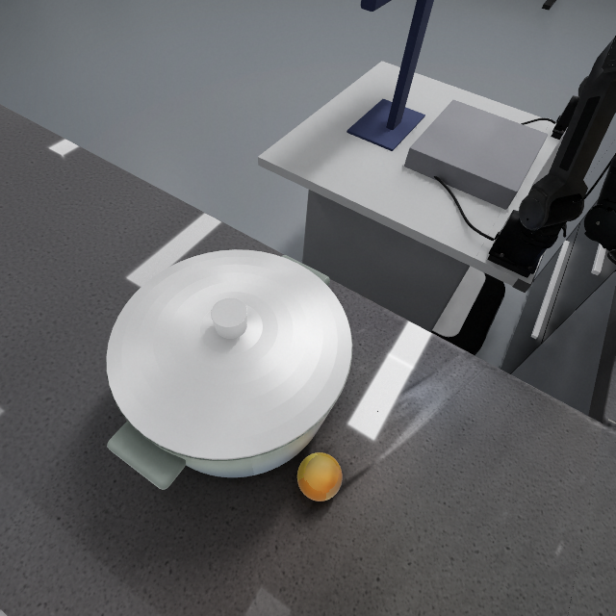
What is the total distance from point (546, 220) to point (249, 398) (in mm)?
634

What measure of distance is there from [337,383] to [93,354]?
0.365 metres

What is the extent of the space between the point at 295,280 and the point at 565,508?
0.423 m

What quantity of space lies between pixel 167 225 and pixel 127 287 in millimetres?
147

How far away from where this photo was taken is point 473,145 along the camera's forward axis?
1.012 m

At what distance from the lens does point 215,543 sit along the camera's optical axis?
446mm

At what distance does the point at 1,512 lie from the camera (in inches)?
17.77

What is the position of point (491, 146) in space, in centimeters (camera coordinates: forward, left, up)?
(101.6, -45.6, 40.1)

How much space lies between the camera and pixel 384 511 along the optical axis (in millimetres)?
475

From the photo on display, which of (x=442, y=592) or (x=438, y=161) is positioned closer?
(x=442, y=592)

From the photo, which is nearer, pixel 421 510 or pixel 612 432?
pixel 421 510

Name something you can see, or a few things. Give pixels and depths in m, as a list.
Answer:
- pot lid [232,346]: 0.411 m
- orange [320,485]: 0.445 m

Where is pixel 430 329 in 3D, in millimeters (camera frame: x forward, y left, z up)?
(1308, -393, -69)

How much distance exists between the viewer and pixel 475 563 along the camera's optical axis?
17.72 inches

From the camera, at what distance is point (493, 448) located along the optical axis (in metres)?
0.527

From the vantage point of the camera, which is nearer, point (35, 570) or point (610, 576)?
point (35, 570)

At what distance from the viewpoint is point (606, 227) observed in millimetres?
639

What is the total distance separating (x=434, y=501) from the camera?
485 mm
